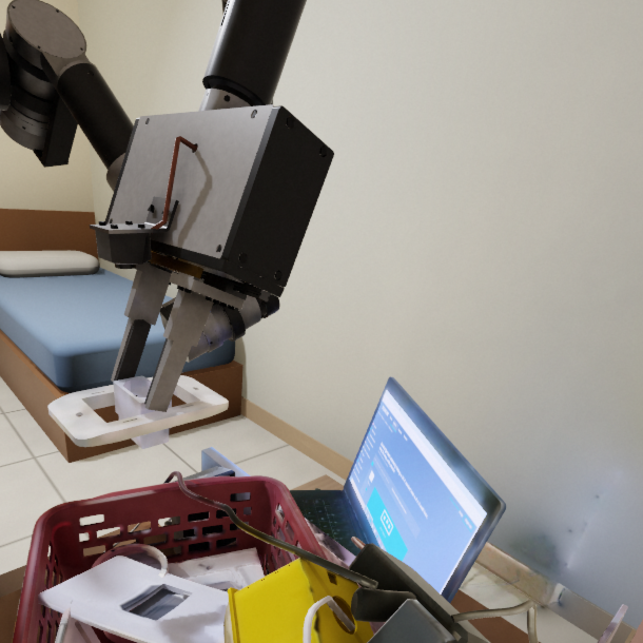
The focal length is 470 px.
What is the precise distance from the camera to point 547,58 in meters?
1.429

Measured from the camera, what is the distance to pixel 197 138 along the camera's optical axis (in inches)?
11.38

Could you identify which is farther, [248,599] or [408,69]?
[408,69]

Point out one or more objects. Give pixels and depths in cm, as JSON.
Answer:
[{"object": "white cover plate", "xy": [103, 596], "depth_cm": 26.4}]

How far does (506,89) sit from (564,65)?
0.149m

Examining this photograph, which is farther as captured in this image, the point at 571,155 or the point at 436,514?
the point at 571,155

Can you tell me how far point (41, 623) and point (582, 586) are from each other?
1.639 metres

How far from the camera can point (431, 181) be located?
168.7 cm

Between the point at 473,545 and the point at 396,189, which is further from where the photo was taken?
the point at 396,189

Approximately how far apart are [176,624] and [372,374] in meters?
1.697

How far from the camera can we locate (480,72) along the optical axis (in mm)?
1557

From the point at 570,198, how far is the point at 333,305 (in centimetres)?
92.7

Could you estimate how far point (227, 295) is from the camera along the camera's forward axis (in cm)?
27.9

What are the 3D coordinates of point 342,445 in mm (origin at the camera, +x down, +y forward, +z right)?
(568, 2077, 89)

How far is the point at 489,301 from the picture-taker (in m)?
1.566

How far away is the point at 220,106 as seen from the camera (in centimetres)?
29.6

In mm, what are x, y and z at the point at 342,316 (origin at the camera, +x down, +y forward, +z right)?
(0, 2014, 78)

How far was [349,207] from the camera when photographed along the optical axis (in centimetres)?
194.1
